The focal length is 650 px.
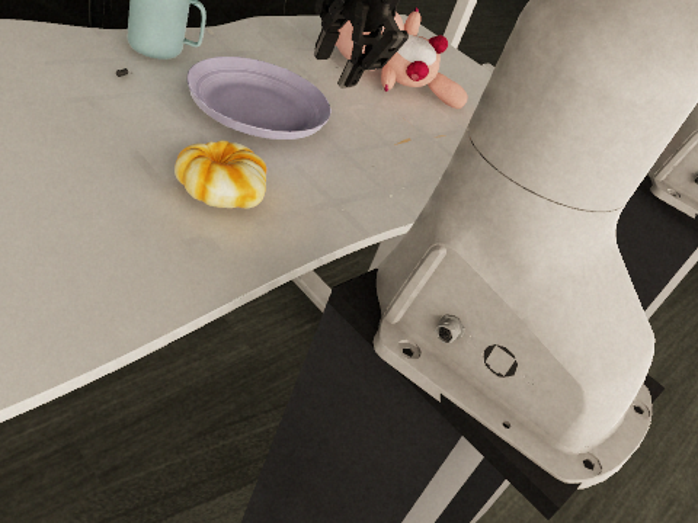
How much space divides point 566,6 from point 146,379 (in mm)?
1196

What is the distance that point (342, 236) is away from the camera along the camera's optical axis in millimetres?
733

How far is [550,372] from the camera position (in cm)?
39.3

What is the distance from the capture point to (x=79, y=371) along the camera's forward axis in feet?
1.65

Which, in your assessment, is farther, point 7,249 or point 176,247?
point 176,247

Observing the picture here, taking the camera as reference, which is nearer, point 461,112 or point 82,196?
point 82,196

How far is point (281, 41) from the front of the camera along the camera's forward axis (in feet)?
3.58

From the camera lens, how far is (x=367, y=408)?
1.641 feet

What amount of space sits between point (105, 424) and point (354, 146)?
0.75m

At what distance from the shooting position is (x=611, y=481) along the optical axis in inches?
59.63

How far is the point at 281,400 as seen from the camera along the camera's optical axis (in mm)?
1408

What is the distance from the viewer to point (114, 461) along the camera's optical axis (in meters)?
1.19

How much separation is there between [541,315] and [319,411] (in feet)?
0.76

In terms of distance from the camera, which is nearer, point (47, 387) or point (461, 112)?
point (47, 387)

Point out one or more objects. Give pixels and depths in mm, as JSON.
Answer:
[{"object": "teal mug", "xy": [163, 29], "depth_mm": 879}, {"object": "purple plate", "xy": [237, 84], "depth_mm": 919}, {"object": "pink plush toy", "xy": [422, 70], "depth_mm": 1030}]

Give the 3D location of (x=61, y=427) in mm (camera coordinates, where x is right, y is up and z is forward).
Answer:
(-532, -309, 1213)

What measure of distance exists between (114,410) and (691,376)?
5.255ft

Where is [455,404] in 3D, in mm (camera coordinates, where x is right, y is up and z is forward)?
(68, -91, 416)
